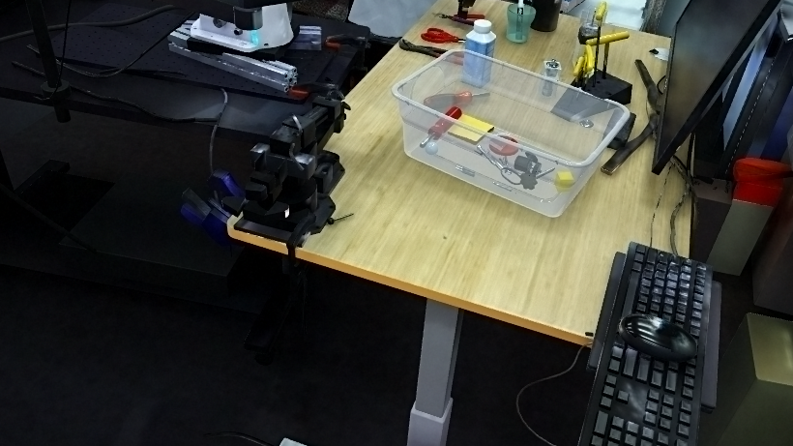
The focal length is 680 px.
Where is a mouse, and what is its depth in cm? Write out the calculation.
Pixel: (671, 343)
Endpoints: (619, 325), (697, 351)
Apparent size = √((697 - 619)² + (351 - 325)²) = 82 px
True size ≈ 10.7 cm
Depth = focal length × true size / apparent size = 680 × 10.7 / 82 = 88.7 cm
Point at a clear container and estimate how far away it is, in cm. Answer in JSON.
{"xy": [488, 94], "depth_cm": 142.0}
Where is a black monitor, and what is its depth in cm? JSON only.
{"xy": [731, 22], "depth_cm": 119.5}
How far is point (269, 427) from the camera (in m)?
1.710
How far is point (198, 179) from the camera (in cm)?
246.4
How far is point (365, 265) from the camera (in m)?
1.076
